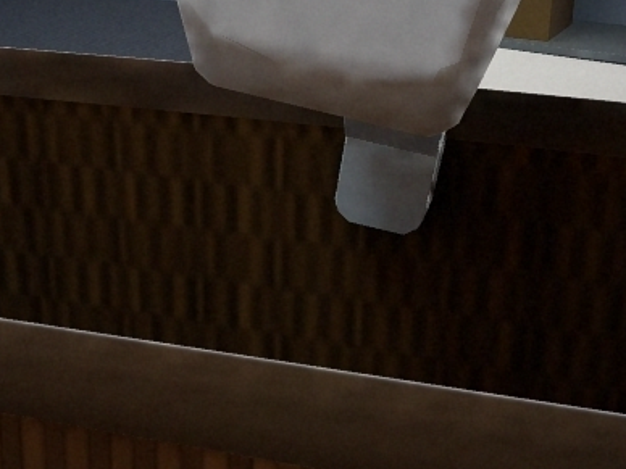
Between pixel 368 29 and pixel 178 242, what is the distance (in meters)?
0.14

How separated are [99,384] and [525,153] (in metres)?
0.13

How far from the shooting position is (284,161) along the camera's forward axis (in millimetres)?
244

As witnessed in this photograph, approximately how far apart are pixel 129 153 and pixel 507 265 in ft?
0.28

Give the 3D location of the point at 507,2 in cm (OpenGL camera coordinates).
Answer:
(2.2, 2.6, -12.7)

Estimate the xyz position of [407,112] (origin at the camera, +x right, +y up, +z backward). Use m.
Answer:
(0.011, 0.014, -0.133)

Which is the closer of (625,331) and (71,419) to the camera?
(71,419)

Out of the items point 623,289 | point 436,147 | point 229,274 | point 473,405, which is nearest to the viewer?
point 473,405

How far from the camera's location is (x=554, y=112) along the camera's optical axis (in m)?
0.22

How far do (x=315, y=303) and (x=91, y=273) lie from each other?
0.05m

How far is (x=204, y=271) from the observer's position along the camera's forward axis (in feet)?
0.85

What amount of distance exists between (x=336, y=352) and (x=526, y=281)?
46 mm

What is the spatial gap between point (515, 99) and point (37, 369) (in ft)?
0.44

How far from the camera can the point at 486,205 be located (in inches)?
9.29

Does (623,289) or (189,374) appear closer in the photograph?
(189,374)

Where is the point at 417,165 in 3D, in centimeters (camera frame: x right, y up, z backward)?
(2.0, 1.3, -22.0)

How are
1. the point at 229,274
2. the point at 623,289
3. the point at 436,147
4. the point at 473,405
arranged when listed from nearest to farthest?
the point at 473,405 → the point at 436,147 → the point at 623,289 → the point at 229,274

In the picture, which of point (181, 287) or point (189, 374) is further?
point (181, 287)

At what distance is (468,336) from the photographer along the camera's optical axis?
24.8 centimetres

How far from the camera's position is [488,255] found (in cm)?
24.0

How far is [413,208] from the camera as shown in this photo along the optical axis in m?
0.22

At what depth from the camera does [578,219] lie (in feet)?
0.76

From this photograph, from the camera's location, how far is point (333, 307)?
0.833ft
